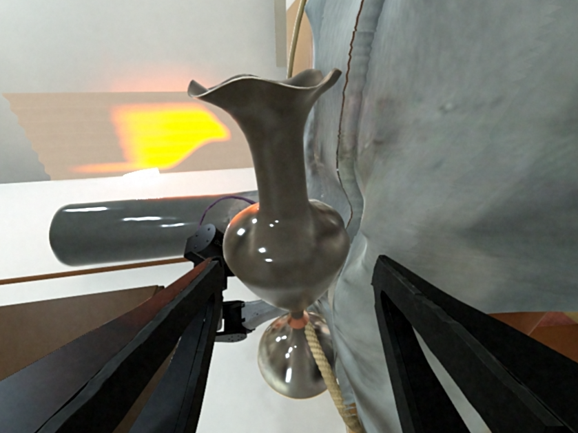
Question: Please tell me the depth of the vase at column 293, row 250 as seen from the camera. [centimeters]
Answer: About 14 cm.

Question: How far from the spot at column 530, row 229 is the vase at column 293, row 250 in centimeters?
Answer: About 10 cm.

Question: Hey, which is nearer the camera, the spot at column 224, row 195 or the spot at column 359, row 316?
Answer: The spot at column 359, row 316.

Question: What is the Euclidean distance between the spot at column 359, row 316 and the spot at column 441, row 131 in centimeters?
Answer: About 10 cm.

